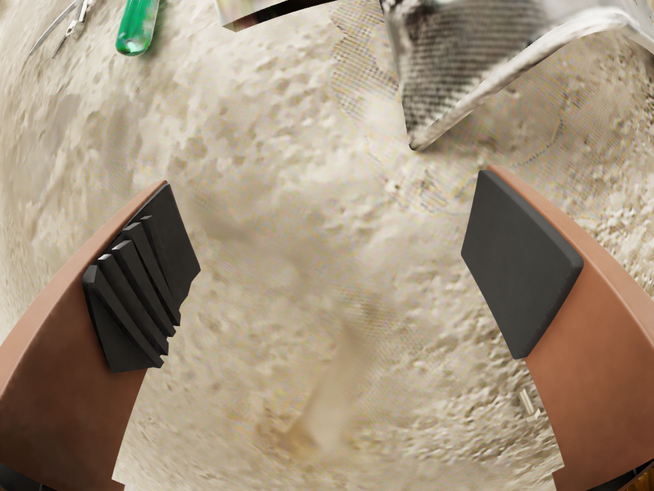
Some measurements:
Q1. Estimate how much forward motion is left before the fingertips draw even with the green handled screwdriver at pixel (131, 41). (Unit: inches)
A1. 5.2

Q2. Side offset from my fingertips to the green handled screwdriver at pixel (131, 41) in inches? Positive means right.
A2. -5.3

Q3. Which side would I find the surface at (467, 2) on relative to my fingers, left or right?
A3. right

